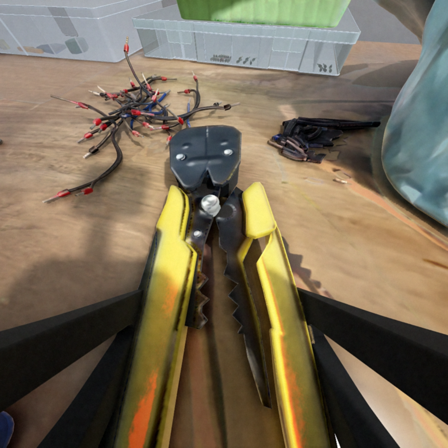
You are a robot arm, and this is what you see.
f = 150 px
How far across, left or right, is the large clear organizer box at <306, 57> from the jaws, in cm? 11.9 right
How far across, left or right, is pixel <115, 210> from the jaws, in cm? 7.5 left
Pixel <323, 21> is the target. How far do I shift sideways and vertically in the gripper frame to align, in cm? 12.9 right; 26.8 up
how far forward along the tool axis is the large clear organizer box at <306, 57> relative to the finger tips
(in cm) 19.4
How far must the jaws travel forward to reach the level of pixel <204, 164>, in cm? 2.9
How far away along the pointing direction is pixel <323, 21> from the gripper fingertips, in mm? 173
